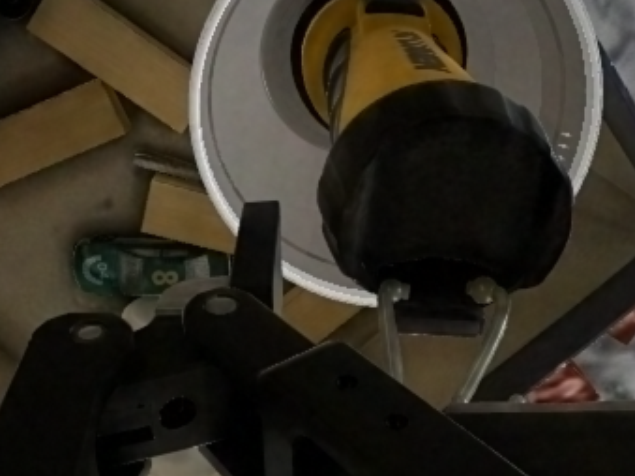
range the wooden block at (x=75, y=14) to pixel (x=238, y=244) - 0.226 m.
pixel (x=109, y=23) / pixel (x=429, y=75) distance - 0.187 m.
pixel (x=429, y=75) distance from viewpoint - 0.190 m.
pixel (x=191, y=6) depth value - 0.344 m.
viewer distance to the wooden block at (x=75, y=14) - 0.329 m.
